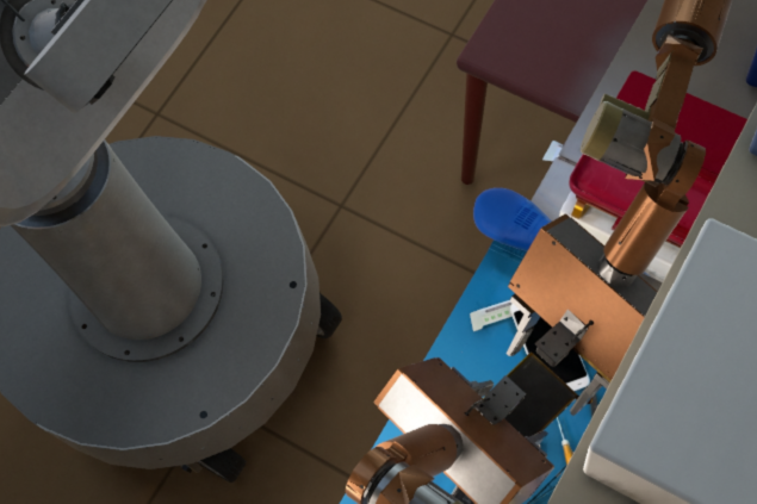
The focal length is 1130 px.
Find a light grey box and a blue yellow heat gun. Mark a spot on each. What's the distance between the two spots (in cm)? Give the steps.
Light grey box: at (756, 391), depth ≈ 66.8 cm
Blue yellow heat gun: at (497, 216), depth ≈ 134.4 cm
Difference across the image ≈ 17.1 cm
Depth difference = 134.4 - 66.8 = 67.6 cm
Total distance = sqrt(difference across the image^2 + depth difference^2) = sqrt(17.1^2 + 67.6^2) = 69.7 cm
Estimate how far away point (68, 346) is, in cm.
179.9
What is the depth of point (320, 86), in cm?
235.4
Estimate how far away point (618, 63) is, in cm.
146.4
